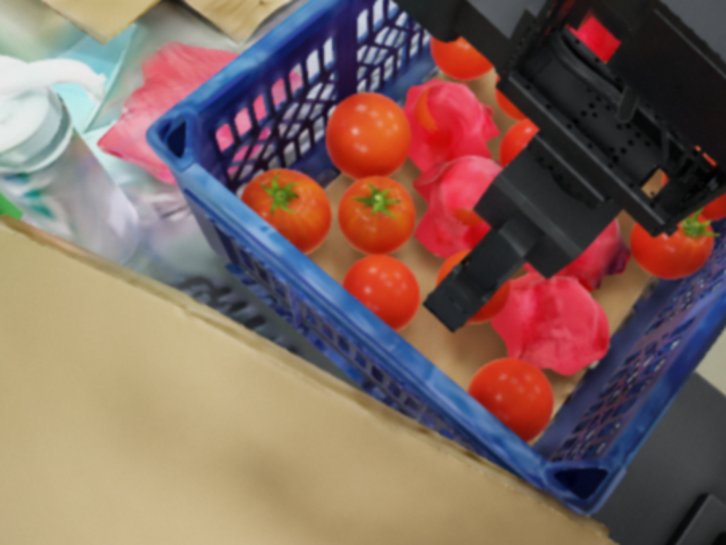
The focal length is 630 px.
> How far does the camera sit from the tomato at (355, 127)? Answer in cm. Just the number.
50.0
> What's the distance from my viewpoint to the spot at (660, 16)? Answer in cm. Just the number.
19.0
> Depth check: which is nearer the camera, the spot at (261, 77) or the spot at (693, 488)?
spot at (261, 77)
> Which lies at the greater depth: the spot at (574, 302) or the blue crate at (188, 137)?
spot at (574, 302)
> distance from camera to the spot at (13, 94)? Answer in cm. Just the number.
38.4
